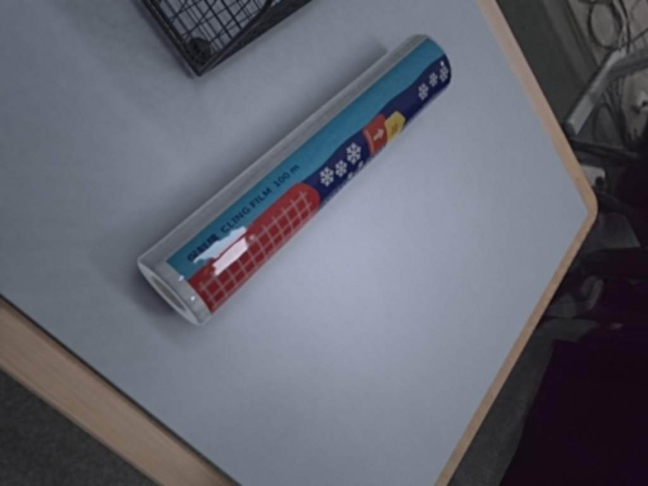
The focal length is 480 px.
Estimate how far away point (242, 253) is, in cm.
29.9
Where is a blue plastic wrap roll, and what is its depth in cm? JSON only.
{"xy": [411, 81], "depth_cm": 37.9}
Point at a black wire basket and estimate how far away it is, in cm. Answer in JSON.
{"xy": [272, 19], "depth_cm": 32.0}
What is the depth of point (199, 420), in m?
0.341
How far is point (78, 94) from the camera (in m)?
0.303
